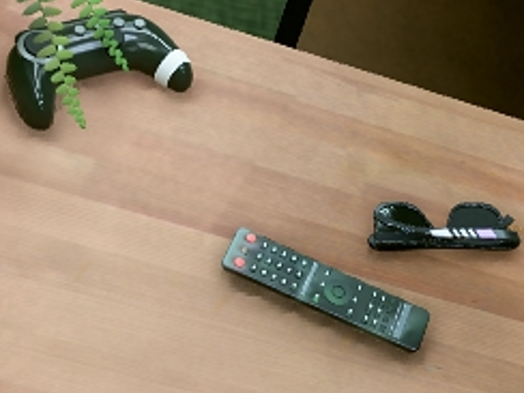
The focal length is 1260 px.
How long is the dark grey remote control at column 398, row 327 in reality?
It measures roughly 17.8 centimetres.
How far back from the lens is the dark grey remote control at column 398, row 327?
Approximately 104.8 centimetres.
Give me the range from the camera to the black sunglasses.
113.4 centimetres or so.
